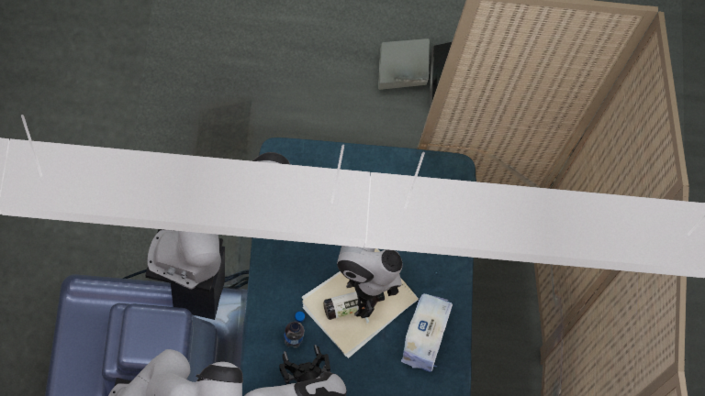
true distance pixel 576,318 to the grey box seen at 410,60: 1.35 m
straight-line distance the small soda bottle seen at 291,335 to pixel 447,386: 0.51 m
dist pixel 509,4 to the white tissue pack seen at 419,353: 1.12 m
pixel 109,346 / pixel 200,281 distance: 0.34 m
